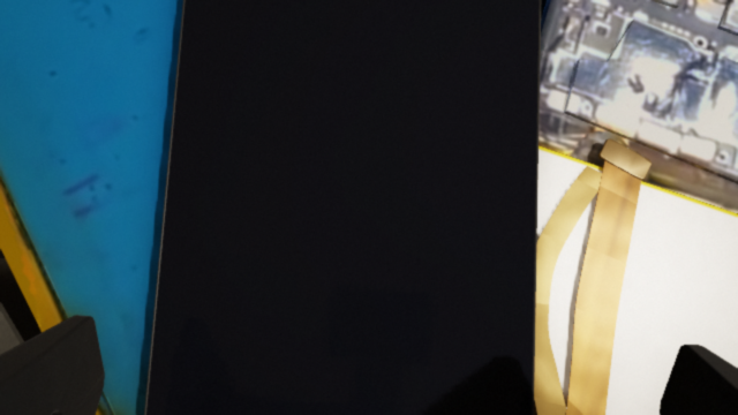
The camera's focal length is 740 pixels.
What is the distance between the camera and the spot at <577, 216>, in millimetres? Close to 156 mm.
In three-dimensional space, how far apart are the spot at <705, 316> and the orange ribbon cable located at <626, 174>, in millimetres? roughly 35 mm
Tell me the distance from the viewpoint to the orange ribbon cable located at <626, 174>. Answer in millimetres. Estimated at 158 mm.
Checking: how far is the spot at <279, 250> from the spot at <88, 262>, in millimetres? I get 40 mm.
Estimate the distance from the camera to the spot at <705, 316>. Answer in millimetres. Depth: 157 mm.
